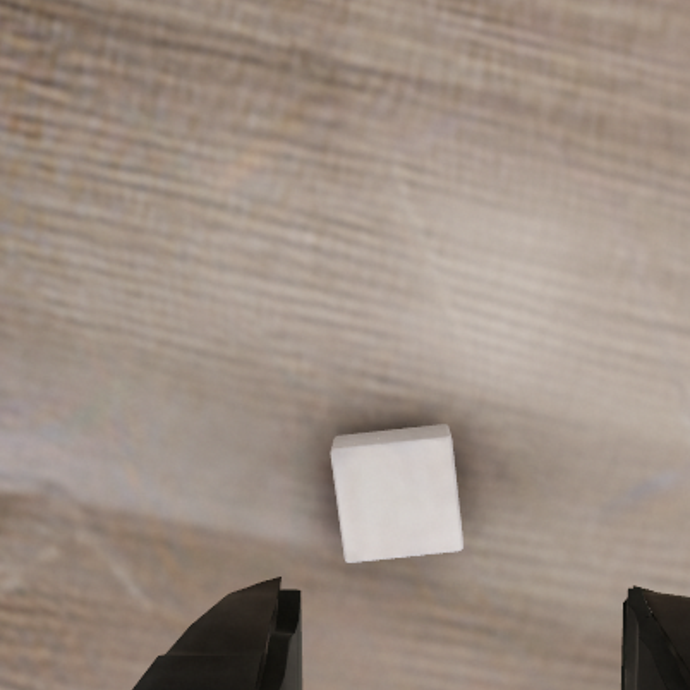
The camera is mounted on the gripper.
### Sideways move to line up with the small white block near (378, 484), please. (in mm) Number only. Positive means left.
+16

### For the fingers to point straight at the spot at pixel (215, 476), how much horizontal and vertical travel is needed, in mm? Number only. Positive means left and down.
(+59, +0)

### How far past the fingertips, in the pointing direction, is the small white block near (378, 484), in mm? Number only.
79

### move needed by the fingertips to reach the spot at pixel (522, 24), gripper frame
(in mm) Number only. Use signs: + is left and down and forward.
(-19, -112, +98)

### Is the spot at pixel (24, 450) positioned to the left or right of the gripper in this frame?
left

### What forward distance along the approach axis separates the fingertips from the spot at pixel (24, 450), in mm? Number only.
94

